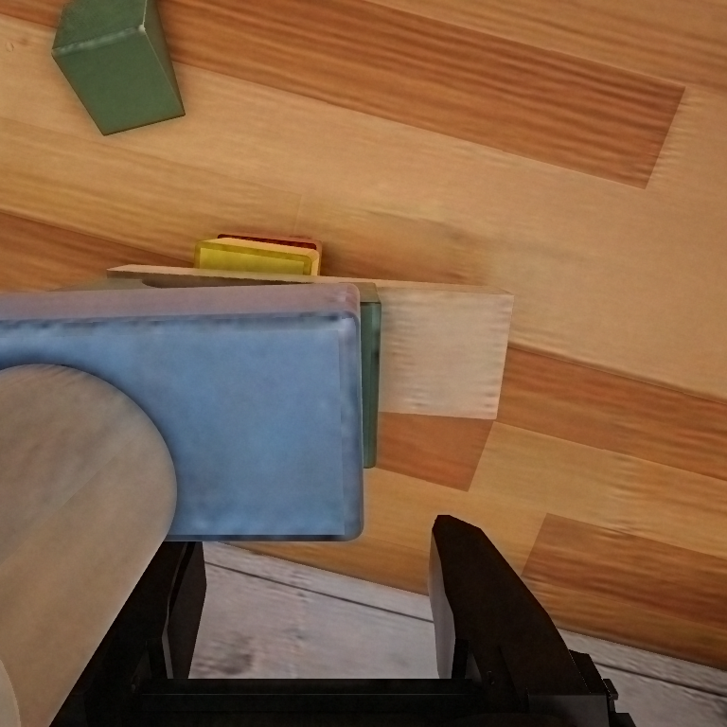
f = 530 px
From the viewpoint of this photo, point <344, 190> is 17.9 cm away.
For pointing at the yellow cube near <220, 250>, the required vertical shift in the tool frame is up.
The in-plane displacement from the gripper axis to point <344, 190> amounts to 0.8 cm to the right and 7.7 cm up.
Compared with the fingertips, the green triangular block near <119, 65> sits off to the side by 6.0 cm to the left.
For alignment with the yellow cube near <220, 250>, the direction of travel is left.
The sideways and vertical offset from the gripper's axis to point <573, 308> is 8.8 cm to the right and 3.9 cm up.
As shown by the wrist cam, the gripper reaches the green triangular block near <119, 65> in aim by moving up.
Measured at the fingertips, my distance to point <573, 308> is 12.3 cm.
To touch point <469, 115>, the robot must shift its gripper 4.8 cm to the right, 10.0 cm up and 8.4 cm forward.
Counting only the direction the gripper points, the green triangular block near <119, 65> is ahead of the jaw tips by 7.6 cm.
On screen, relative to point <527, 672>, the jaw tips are higher.
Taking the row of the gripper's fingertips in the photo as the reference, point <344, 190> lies above it.
